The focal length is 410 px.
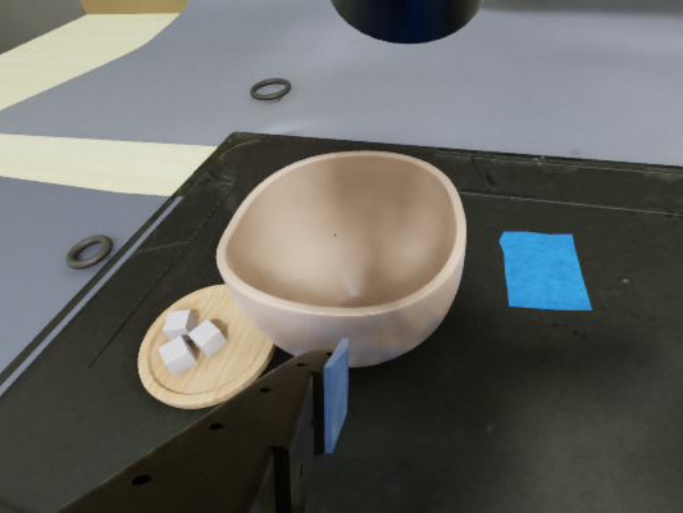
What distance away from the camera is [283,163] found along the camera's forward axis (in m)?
0.285

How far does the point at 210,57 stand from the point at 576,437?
481 millimetres

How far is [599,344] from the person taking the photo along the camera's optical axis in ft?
0.529

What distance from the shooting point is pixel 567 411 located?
0.146 m

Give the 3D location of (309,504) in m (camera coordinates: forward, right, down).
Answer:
(0.138, -0.011, 0.084)

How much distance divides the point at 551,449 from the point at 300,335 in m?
0.097

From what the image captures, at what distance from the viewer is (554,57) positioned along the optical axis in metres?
0.352

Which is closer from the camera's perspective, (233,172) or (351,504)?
(351,504)

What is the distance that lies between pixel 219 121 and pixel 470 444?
0.310m

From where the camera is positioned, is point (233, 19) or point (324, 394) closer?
point (324, 394)

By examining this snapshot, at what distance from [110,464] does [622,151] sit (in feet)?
1.034

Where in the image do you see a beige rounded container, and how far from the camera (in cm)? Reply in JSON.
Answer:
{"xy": [362, 267], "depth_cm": 18.5}

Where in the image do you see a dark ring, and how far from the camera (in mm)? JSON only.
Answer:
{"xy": [91, 240], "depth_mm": 248}

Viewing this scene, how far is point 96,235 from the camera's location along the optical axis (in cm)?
24.9

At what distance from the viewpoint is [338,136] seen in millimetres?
306

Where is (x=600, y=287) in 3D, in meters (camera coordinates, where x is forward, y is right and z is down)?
(0.180, 0.118, 0.014)

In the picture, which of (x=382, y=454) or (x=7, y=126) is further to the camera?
(x=7, y=126)

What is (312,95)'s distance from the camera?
360 mm

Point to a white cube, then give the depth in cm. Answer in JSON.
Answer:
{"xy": [209, 334], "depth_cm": 17.5}

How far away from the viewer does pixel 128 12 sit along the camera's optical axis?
2.060ft
